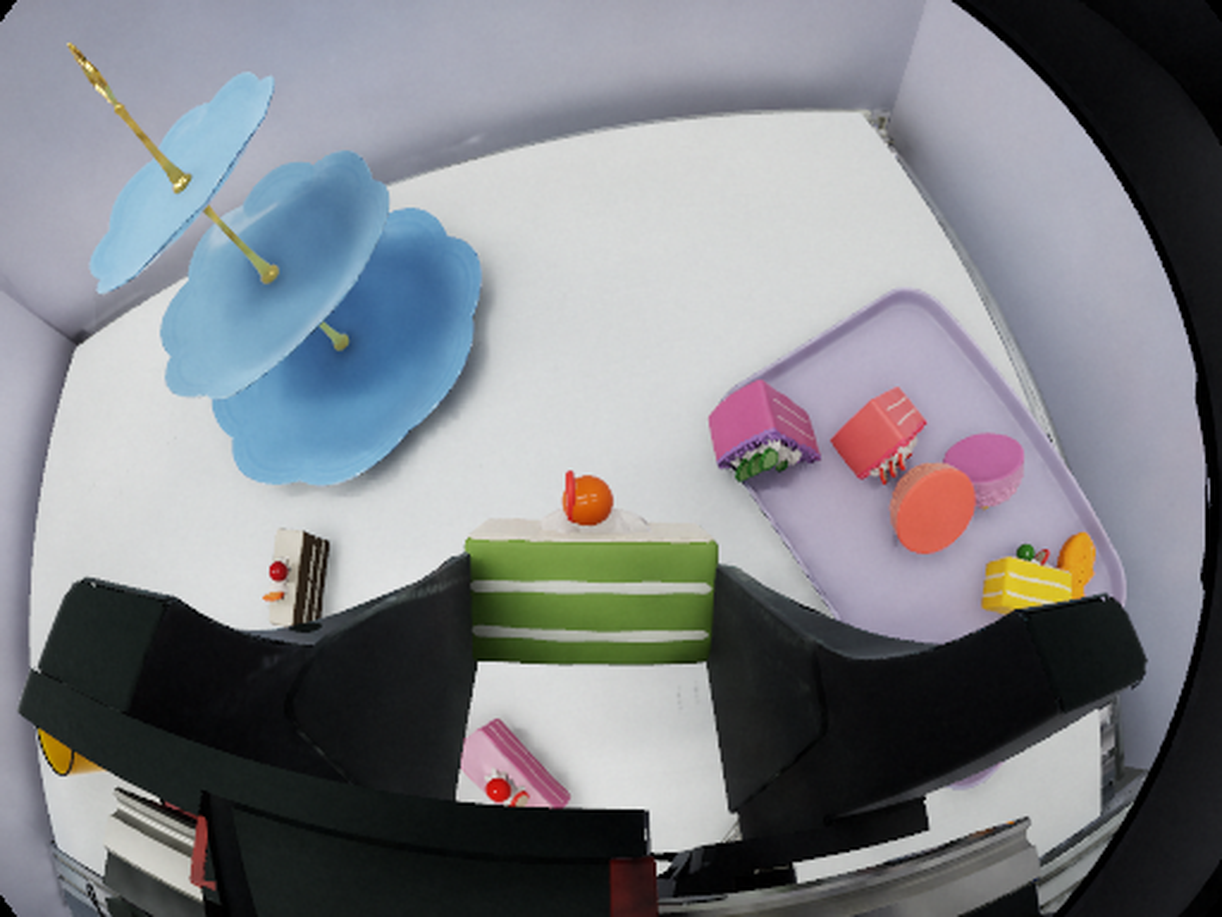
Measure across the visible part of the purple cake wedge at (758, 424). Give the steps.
True size ≈ 4.8 cm
Edge pixels: (747, 384), (771, 467)
Size in the image = sqrt((771 - 747)^2 + (467 - 384)^2) = 86 px
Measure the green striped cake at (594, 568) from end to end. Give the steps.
True size ≈ 6.2 cm
Edge pixels: (470, 568), (715, 568)
Size in the image = 715 - 470 = 245 px
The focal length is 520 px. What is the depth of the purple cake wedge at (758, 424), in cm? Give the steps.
Depth = focal length * true size / size in the image = 520 * 4.8 / 86 = 29.0 cm
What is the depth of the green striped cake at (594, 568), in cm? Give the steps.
Depth = focal length * true size / size in the image = 520 * 6.2 / 245 = 13.2 cm
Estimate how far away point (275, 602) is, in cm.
28.2
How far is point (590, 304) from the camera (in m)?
0.372
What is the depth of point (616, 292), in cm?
37.4
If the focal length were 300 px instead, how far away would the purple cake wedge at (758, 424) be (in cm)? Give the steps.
Depth = focal length * true size / size in the image = 300 * 4.8 / 86 = 16.7 cm
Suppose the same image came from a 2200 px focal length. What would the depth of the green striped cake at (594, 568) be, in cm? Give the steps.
Depth = focal length * true size / size in the image = 2200 * 6.2 / 245 = 55.7 cm
